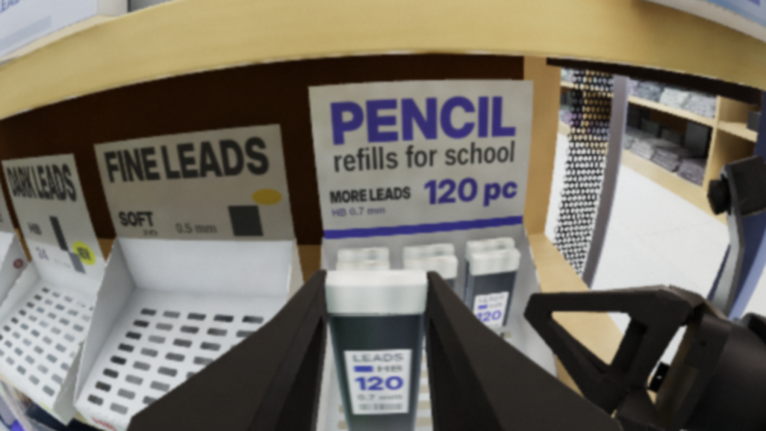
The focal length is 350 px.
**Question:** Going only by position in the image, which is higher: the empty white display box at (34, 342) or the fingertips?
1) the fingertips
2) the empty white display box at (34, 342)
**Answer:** 1)

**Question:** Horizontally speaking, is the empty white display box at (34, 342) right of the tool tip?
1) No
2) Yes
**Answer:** 1)

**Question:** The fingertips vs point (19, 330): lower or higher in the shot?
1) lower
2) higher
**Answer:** 2)

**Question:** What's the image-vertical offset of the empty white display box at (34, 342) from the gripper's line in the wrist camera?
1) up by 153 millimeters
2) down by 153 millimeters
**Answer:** 2)

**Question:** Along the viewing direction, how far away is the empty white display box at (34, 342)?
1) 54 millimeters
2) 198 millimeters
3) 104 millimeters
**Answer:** 2)

